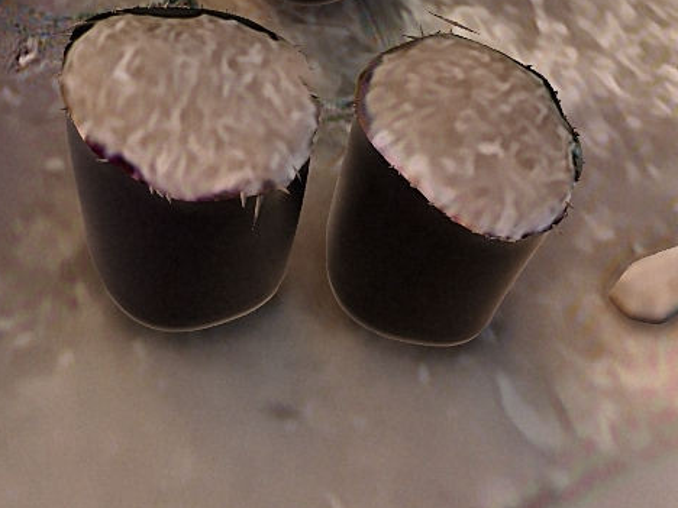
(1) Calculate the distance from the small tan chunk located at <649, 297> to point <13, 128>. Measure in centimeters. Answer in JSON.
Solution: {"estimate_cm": 29.6}
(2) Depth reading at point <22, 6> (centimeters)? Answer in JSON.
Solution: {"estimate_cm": 76.0}
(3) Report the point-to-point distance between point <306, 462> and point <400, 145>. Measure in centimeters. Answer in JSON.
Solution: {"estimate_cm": 13.8}
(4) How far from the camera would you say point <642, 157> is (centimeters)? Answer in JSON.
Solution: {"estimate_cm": 75.0}
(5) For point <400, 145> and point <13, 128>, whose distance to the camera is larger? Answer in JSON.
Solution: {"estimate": "point <13, 128>"}
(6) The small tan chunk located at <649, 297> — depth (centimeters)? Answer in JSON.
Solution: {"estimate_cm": 69.5}
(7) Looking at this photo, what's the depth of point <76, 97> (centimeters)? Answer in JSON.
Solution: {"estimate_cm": 58.9}
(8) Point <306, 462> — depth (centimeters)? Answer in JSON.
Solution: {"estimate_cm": 63.9}
